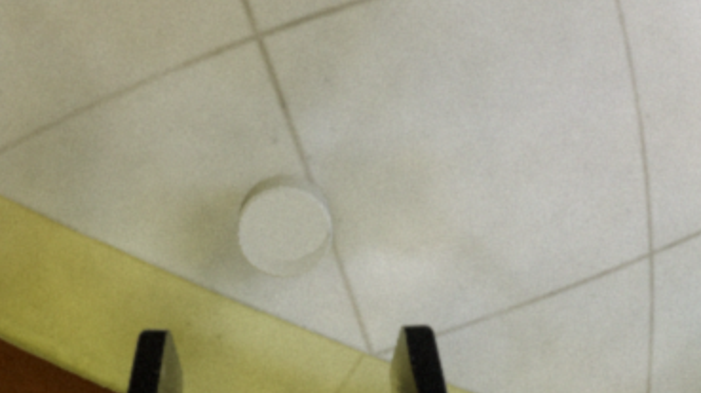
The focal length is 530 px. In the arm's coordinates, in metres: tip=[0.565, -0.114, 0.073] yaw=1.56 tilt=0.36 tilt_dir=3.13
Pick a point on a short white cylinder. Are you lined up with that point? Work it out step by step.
Short white cylinder: pixel (265, 234)
Where the gripper would land: (288, 267)
Error right in the image ≈ -0.006 m
Error up in the image ≈ 0.017 m
Image right, in the arm's axes = (cos(yaw), sin(yaw)) = (cos(1.56), sin(1.56)) = (0.011, 1.000)
Image up, in the arm's axes = (-sin(yaw), cos(yaw)) = (-1.000, 0.011)
Move = error right · image right + error up · image up = -0.006 · (0.011, 1.000) + 0.017 · (-1.000, 0.011) = (-0.017, -0.006) m
Target = tip + move = (0.565, -0.114) + (-0.017, -0.006) = (0.548, -0.120) m
Distance to move = √((-0.017)² + (-0.006)²) = 0.018 m
Lined up (within 0.02 m)? 0.018 < 0.02, so yes
